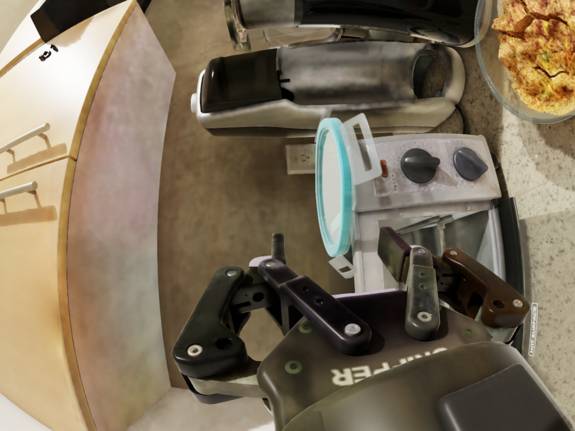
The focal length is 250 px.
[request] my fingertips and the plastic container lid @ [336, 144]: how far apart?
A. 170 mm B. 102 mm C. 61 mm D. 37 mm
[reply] B.
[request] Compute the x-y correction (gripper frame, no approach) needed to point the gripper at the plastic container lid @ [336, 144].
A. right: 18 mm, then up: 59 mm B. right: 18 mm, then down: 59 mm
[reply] A.
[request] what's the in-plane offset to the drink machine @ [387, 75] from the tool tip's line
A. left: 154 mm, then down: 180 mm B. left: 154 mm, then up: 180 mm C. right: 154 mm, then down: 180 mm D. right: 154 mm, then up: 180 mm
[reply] D.
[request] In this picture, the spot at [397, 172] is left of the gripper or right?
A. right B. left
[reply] A.
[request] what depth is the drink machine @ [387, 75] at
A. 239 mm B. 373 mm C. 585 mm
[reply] B.
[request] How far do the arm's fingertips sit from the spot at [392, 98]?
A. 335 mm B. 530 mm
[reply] A.
